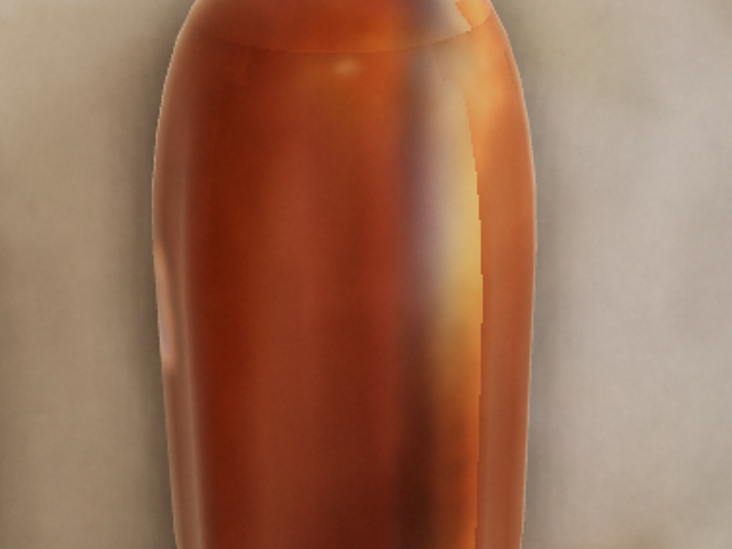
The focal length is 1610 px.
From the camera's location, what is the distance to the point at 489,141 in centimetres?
7.5

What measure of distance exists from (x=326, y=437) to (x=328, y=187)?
13 mm

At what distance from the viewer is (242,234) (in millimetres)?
74

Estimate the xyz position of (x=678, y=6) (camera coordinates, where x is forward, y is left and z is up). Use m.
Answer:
(0.088, -0.017, 0.015)

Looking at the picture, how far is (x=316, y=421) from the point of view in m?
0.077

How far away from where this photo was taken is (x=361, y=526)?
8.0 cm

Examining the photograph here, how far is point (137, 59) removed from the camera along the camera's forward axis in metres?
0.089

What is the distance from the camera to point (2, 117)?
0.091 m

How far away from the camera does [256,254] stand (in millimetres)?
74

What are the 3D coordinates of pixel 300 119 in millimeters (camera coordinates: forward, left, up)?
(72, 3, 7)

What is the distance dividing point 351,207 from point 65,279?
0.092 ft

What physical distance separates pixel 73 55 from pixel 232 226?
0.069ft

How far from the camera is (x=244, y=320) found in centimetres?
7.6
